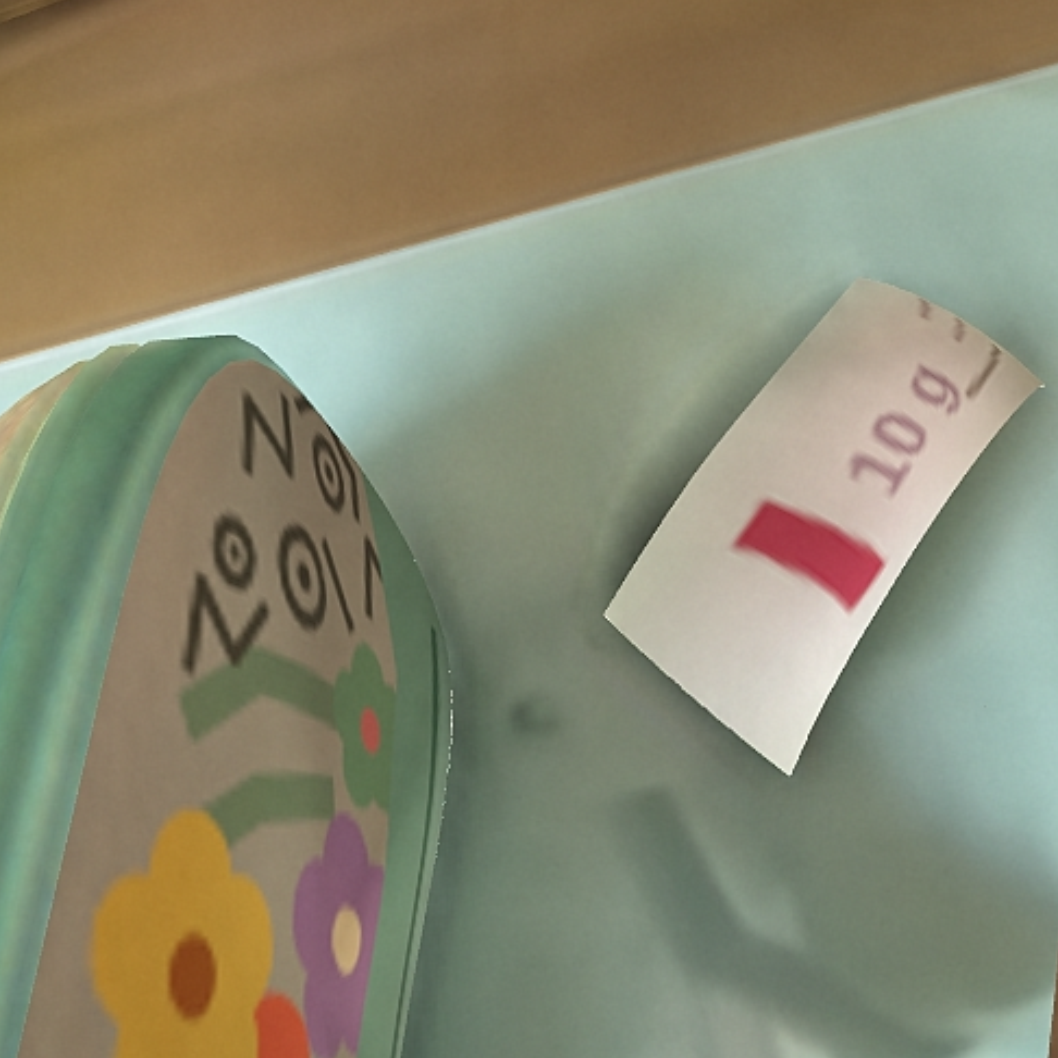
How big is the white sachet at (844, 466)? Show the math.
Physical span: about 10.5 cm
Endpoints: (693, 698), (946, 310)
Apparent span = sqrt((946 - 693)^2 + (698 - 310)^2) = 463 px
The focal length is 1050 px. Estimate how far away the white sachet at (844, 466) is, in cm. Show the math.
Depth = focal length * physical span / apparent span = 1050 * 10.5 / 463 = 23.8 cm
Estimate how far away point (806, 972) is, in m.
0.226
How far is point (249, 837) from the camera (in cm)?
14.6
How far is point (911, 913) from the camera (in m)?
0.228
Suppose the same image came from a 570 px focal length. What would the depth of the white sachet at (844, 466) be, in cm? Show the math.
Depth = focal length * physical span / apparent span = 570 * 10.5 / 463 = 12.9 cm
